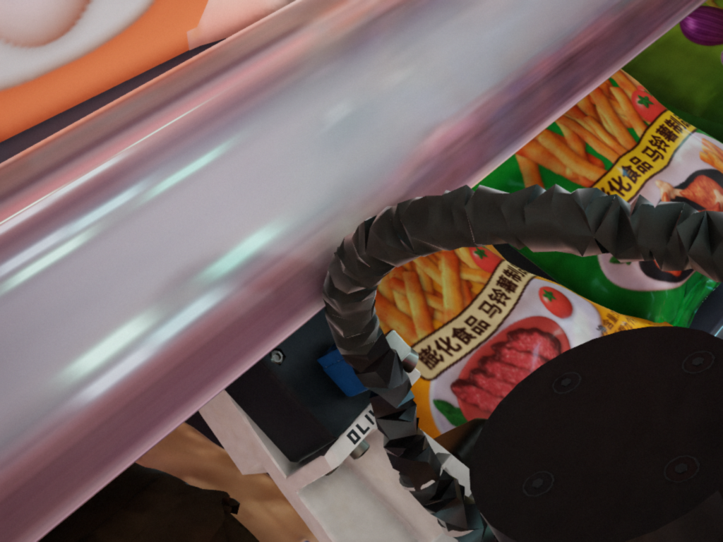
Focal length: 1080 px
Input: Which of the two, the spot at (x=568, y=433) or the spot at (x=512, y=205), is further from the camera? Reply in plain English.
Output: It's the spot at (x=568, y=433).
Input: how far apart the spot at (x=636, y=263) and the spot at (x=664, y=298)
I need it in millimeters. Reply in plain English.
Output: They're about 22 millimetres apart.
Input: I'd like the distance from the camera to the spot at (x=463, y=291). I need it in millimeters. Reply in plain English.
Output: I'd say 493 millimetres.
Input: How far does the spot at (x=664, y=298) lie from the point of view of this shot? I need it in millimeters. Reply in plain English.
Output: Depth: 528 millimetres.
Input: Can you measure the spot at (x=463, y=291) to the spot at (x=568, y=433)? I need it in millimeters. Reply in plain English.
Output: approx 289 millimetres
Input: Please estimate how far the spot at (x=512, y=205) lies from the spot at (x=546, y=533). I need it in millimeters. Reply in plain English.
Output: They're about 60 millimetres apart.
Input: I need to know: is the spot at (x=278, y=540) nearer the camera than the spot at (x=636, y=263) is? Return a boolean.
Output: true
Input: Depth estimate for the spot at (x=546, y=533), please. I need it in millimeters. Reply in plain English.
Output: The spot at (x=546, y=533) sits about 186 millimetres away.
